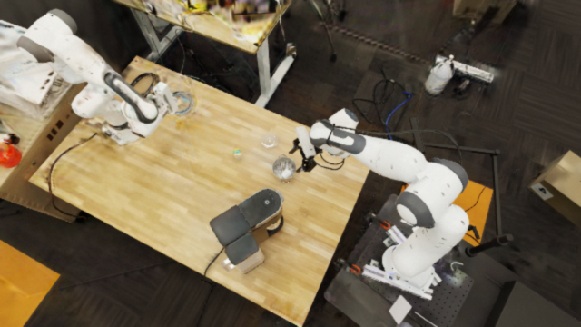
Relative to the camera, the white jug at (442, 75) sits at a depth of 2.66 m.
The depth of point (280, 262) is 1.55 m.
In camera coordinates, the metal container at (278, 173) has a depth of 1.74 m.
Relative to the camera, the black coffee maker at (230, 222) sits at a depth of 1.32 m.
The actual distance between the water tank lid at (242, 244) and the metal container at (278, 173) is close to 0.54 m.
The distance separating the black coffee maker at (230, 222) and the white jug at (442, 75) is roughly 2.17 m.
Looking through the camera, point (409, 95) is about 2.82 m away.
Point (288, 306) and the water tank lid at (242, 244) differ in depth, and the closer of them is the water tank lid at (242, 244).
